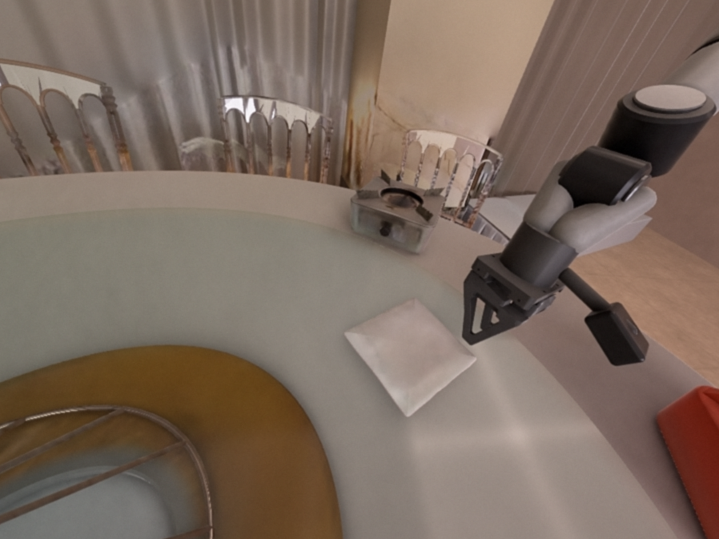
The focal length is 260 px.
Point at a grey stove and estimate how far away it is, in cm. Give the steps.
Pixel: (386, 215)
Edge pixels: (354, 194), (437, 222)
Apparent size = sqrt((437 - 354)**2 + (222 - 194)**2) = 88 px
True size ~ 17.3 cm
Distance = focal length * true size / apparent size = 260 * 17.3 / 88 = 51.1 cm
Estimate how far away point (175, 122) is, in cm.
147.0
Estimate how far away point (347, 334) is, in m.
0.326
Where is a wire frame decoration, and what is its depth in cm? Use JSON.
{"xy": [55, 442], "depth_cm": 17.5}
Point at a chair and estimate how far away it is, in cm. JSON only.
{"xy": [22, 73], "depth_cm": 68.3}
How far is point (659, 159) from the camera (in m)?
0.227
